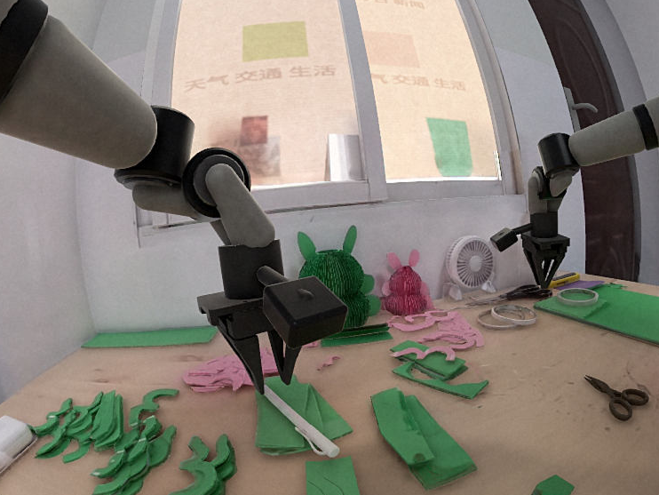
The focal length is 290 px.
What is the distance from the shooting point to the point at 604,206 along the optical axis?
73.9 cm

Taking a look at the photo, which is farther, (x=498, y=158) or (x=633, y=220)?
(x=633, y=220)

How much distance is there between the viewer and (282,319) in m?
0.164

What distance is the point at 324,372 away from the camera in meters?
0.342

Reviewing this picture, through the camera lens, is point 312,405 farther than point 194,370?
No

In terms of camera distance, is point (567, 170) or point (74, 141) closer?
point (74, 141)

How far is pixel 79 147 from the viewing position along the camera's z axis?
11.0cm

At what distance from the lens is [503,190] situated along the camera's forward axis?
65.3cm

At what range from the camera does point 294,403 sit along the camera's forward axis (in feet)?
0.860

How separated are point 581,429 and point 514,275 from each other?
0.483 metres

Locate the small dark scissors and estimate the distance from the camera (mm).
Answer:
(595, 384), 179 mm

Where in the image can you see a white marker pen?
(295,415)

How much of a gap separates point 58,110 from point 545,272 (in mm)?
671

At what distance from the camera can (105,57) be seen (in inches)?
17.68

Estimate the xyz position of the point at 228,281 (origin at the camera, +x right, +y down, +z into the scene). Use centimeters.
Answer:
(-8.4, 2.8, 23.1)

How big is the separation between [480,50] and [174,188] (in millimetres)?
869

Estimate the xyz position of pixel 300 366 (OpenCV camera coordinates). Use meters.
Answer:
(-0.039, 0.160, 0.364)

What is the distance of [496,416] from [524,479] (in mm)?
81

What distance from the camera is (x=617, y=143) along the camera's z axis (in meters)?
0.232
